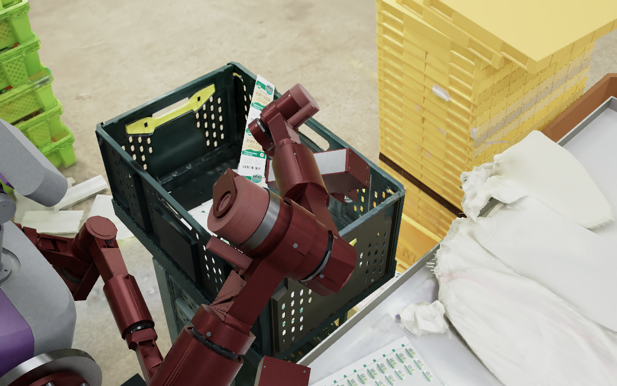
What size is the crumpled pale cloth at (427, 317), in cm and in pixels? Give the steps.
Physical size ~ 9.0 cm
Edge pixels: (400, 319), (446, 316)
Size in pixels = sqrt((446 - 400)**2 + (319 - 316)**2) = 46 px
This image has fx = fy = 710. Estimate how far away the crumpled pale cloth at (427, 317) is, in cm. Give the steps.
Distance = focal length * physical size / size in pixels = 710 * 9.0 / 46 = 138.9 cm
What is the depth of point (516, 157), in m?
1.556
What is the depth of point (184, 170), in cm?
184.5
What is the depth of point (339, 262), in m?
0.749
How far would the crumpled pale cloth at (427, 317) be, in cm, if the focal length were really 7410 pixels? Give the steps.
Distance = focal length * physical size / size in pixels = 7410 * 9.0 / 46 = 1449.8 cm
